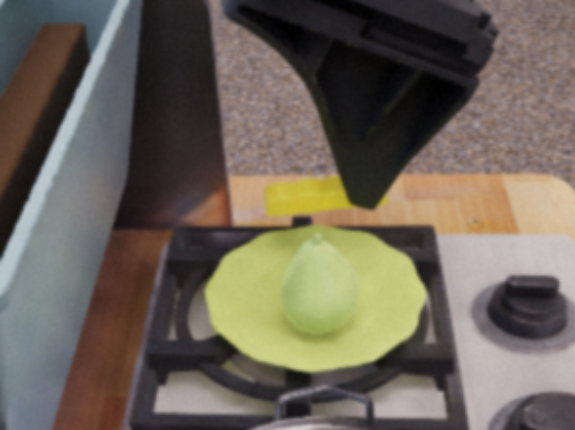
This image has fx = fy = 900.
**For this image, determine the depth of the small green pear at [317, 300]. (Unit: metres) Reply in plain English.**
In this image, the depth of the small green pear at [317, 300] is roughly 0.361 m.

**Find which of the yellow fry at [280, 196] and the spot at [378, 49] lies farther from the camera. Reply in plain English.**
As for the yellow fry at [280, 196] and the spot at [378, 49], the farther away is the yellow fry at [280, 196].

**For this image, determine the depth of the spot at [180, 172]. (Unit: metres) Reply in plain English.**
The spot at [180, 172] sits 0.481 m from the camera.

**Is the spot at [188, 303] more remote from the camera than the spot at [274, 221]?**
no

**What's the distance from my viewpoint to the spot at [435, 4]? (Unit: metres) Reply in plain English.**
Looking through the camera, the spot at [435, 4] is about 0.312 m away.

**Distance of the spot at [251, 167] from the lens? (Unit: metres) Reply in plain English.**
Relative to the camera, the spot at [251, 167] sits at a depth of 1.545 m.

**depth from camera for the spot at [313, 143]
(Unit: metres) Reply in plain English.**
The distance from the camera to the spot at [313, 143] is 1.604 m.

